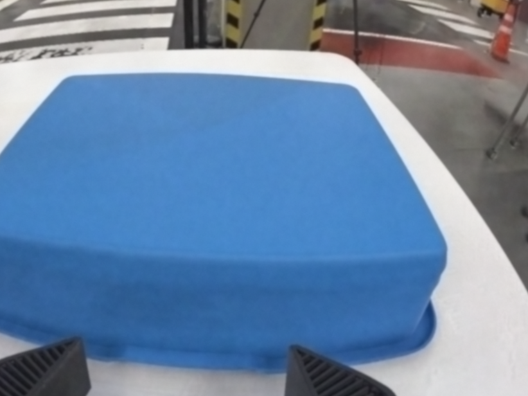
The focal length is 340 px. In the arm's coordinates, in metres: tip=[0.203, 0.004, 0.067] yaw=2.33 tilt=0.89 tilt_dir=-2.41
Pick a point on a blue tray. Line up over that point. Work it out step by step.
Blue tray: at (171, 242)
Where the gripper would land: (193, 386)
Offset right in the picture ~ -0.008 m
Offset up in the picture ~ 0.045 m
Picture right, in the arm's axes = (cos(yaw), sin(yaw)) = (cos(2.33), sin(2.33)) = (-0.688, 0.725)
Picture up, in the arm's axes = (-sin(yaw), cos(yaw)) = (-0.725, -0.688)
Move = offset right * picture right + offset up * picture up = -0.008 * (-0.688, 0.725) + 0.045 * (-0.725, -0.688) = (-0.027, -0.037) m
New position = tip + move = (0.203, 0.004) + (-0.027, -0.037) = (0.176, -0.033) m
Distance to move = sqrt((-0.027)**2 + (-0.037)**2) = 0.046 m
Lined up before moving (within 0.02 m)? 0.046 >= 0.02, so no
